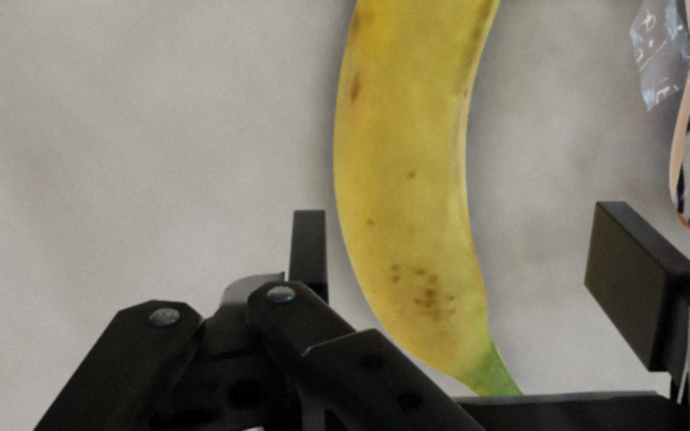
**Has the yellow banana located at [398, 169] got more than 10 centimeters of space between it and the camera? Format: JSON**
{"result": true}

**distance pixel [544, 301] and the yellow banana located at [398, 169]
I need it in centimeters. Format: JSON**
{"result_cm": 9.4}

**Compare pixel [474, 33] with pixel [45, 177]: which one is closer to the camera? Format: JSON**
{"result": "pixel [474, 33]"}

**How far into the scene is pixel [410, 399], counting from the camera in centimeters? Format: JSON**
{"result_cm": 8.9}

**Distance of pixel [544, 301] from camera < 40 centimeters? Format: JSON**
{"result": true}

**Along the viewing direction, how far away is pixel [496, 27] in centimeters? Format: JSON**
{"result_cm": 22.7}

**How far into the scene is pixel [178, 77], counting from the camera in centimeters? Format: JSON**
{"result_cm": 23.0}

